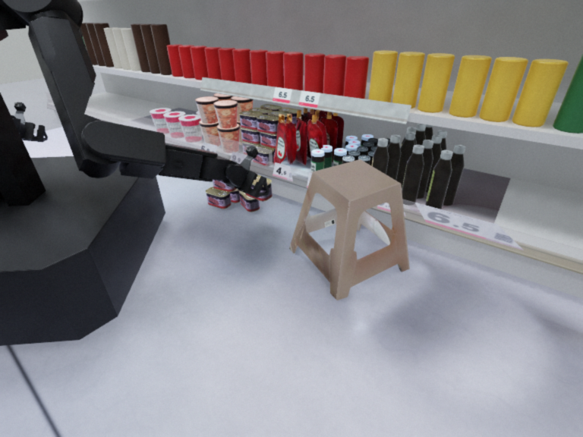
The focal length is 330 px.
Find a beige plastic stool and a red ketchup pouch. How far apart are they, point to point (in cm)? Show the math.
Beige plastic stool: pixel (359, 193), depth ≈ 82.3 cm
Red ketchup pouch: pixel (282, 146), depth ≈ 125.6 cm
Offset in the image plane ≈ 29.7 cm
Depth offset = 125.6 − 82.3 = 43.3 cm
Total distance = √(offset in the image plane² + depth offset²) = √(29.7² + 43.3²) = 52.5 cm
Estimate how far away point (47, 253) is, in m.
0.672
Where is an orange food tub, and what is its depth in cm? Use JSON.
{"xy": [223, 117], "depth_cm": 137.5}
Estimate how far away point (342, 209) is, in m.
0.824
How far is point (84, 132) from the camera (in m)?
0.668
